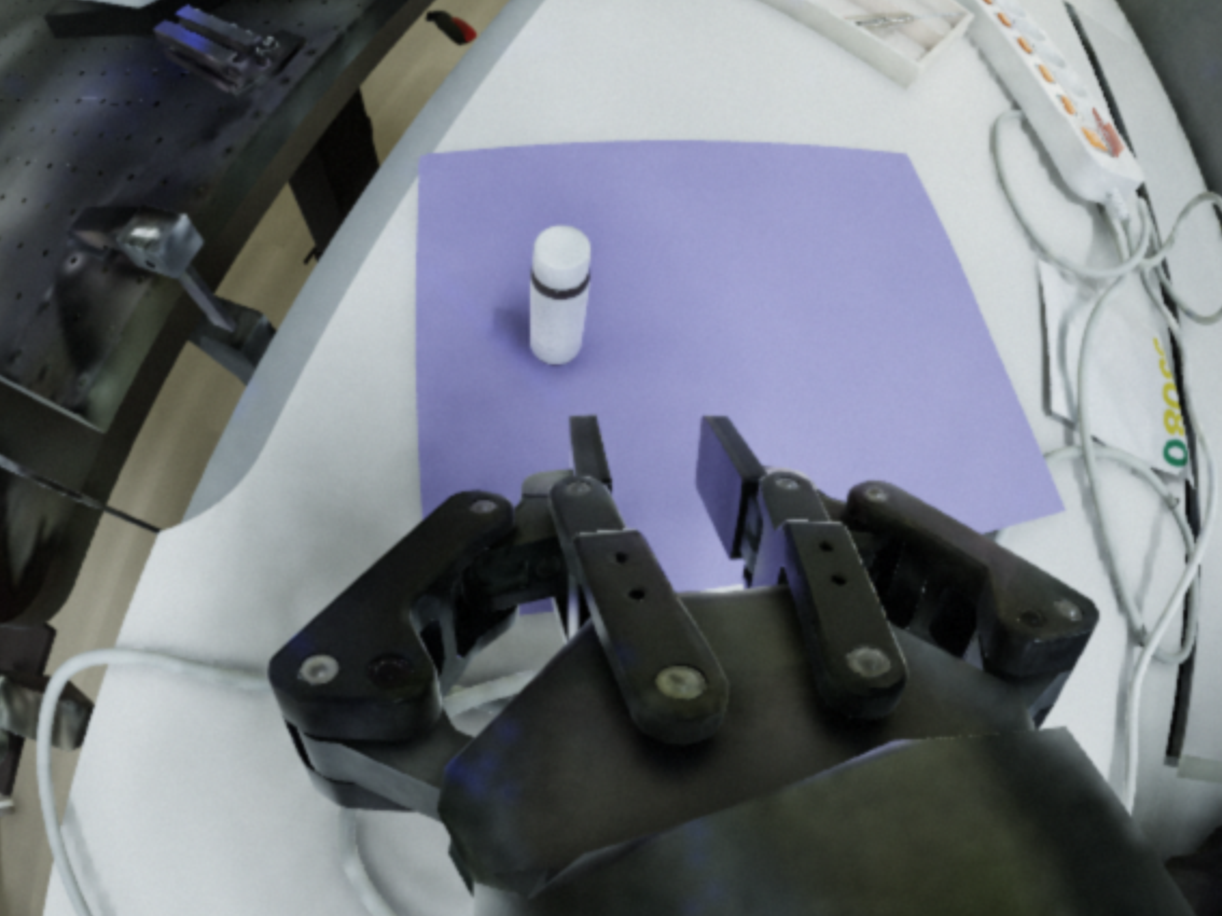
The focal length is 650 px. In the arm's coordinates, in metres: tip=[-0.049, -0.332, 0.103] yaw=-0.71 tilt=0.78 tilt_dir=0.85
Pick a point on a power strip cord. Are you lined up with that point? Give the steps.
Power strip cord: pixel (1117, 563)
Going straight down, the gripper lands at: (604, 533)
Gap right in the image ≈ 0.298 m
Gap up in the image ≈ -0.039 m
Image right, in the arm's axes = (cos(yaw), sin(yaw)) = (cos(-0.71), sin(-0.71)) = (0.758, -0.652)
Image up, in the arm's axes = (-sin(yaw), cos(yaw)) = (0.652, 0.758)
Move = gap right × image right + gap up × image up = 0.298 × (0.758, -0.652) + (-0.039) × (0.652, 0.758) = (0.200, -0.224) m
Goal = tip + move = (-0.049, -0.332) + (0.200, -0.224) = (0.151, -0.556) m
Distance to move = √(0.200² + (-0.224)²) = 0.300 m
Lined up (within 0.02 m)? 0.300 ≥ 0.02, so no
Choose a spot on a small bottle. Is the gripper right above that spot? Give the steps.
Small bottle: pixel (552, 285)
Going straight down, the gripper lands at: (604, 533)
Gap right in the image ≈ -0.023 m
Gap up in the image ≈ 0.080 m
Image right, in the arm's axes = (cos(yaw), sin(yaw)) = (cos(-0.71), sin(-0.71)) = (0.758, -0.652)
Image up, in the arm's axes = (-sin(yaw), cos(yaw)) = (0.652, 0.758)
Move = gap right × image right + gap up × image up = -0.023 × (0.758, -0.652) + 0.080 × (0.652, 0.758) = (0.035, 0.076) m
Goal = tip + move = (-0.049, -0.332) + (0.035, 0.076) = (-0.014, -0.256) m
Distance to move = √(0.035² + 0.076²) = 0.084 m
Lined up (within 0.02 m)? 0.084 ≥ 0.02, so no
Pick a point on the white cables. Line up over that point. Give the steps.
White cables: pixel (1188, 572)
Going straight down, the gripper lands at: (604, 533)
Gap right in the image ≈ 0.341 m
Gap up in the image ≈ -0.054 m
Image right, in the arm's axes = (cos(yaw), sin(yaw)) = (cos(-0.71), sin(-0.71)) = (0.758, -0.652)
Image up, in the arm's axes = (-sin(yaw), cos(yaw)) = (0.652, 0.758)
Move = gap right × image right + gap up × image up = 0.341 × (0.758, -0.652) + (-0.054) × (0.652, 0.758) = (0.223, -0.263) m
Goal = tip + move = (-0.049, -0.332) + (0.223, -0.263) = (0.174, -0.595) m
Distance to move = √(0.223² + (-0.263)²) = 0.345 m
Lined up before moving (within 0.02 m)? 0.345 ≥ 0.02, so no
